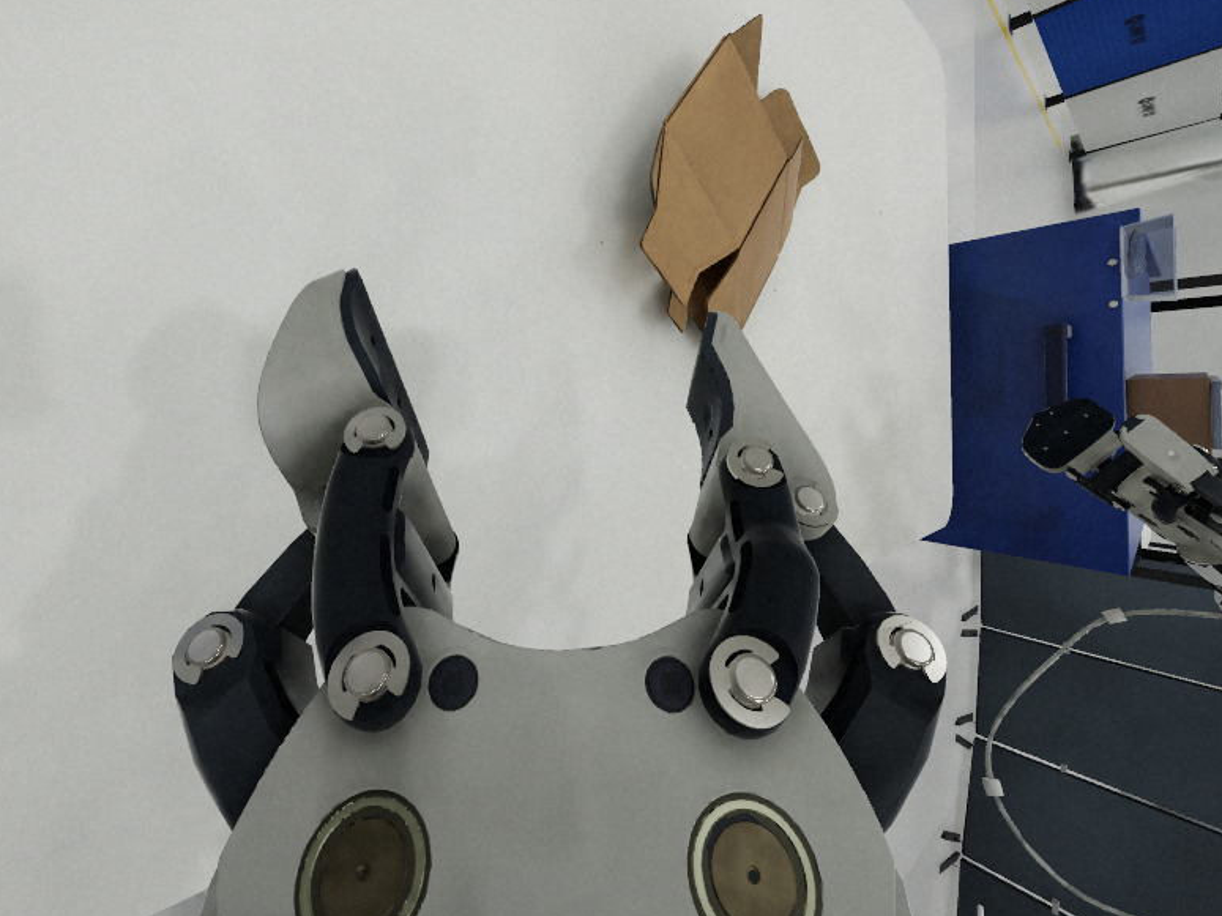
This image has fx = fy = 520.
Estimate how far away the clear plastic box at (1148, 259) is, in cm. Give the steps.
Actual span ~ 8.9 cm
Edges: (1147, 219), (1150, 300)
Apparent span = sqrt((1150 - 1147)**2 + (300 - 219)**2) = 81 px
Depth = focal length * actual span / apparent span = 520 * 8.9 / 81 = 57.1 cm
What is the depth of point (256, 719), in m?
0.066
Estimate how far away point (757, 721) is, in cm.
5.5
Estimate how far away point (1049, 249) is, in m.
0.647
